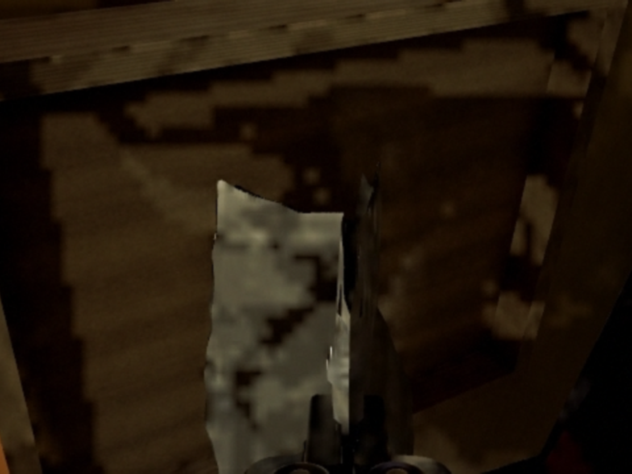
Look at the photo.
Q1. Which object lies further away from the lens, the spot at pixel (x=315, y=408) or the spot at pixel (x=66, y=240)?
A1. The spot at pixel (x=66, y=240)

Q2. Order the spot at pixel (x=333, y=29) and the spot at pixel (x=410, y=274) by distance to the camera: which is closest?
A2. The spot at pixel (x=333, y=29)

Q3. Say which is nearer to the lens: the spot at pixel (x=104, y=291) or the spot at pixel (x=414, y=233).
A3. The spot at pixel (x=104, y=291)

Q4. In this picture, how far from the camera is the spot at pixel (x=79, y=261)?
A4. 0.209 m

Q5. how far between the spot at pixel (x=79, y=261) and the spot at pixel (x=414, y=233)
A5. 0.115 m

